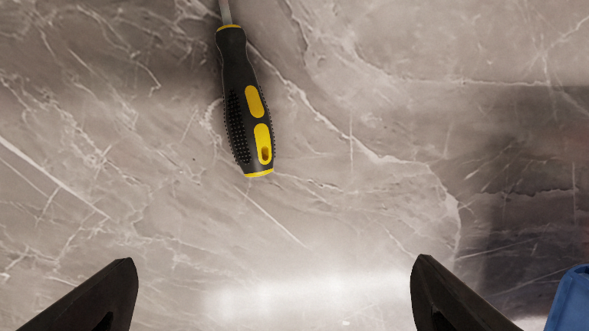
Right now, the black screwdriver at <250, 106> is 9.0 cm from the gripper tips.
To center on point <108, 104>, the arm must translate left.
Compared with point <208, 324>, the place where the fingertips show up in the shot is higher.
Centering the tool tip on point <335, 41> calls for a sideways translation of 3.6 cm to the right.
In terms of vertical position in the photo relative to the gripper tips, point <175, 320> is further down.
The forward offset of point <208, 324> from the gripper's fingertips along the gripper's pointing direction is 4.7 cm.
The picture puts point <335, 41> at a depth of 18.0 cm.
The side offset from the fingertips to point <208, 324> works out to 5.1 cm to the left.
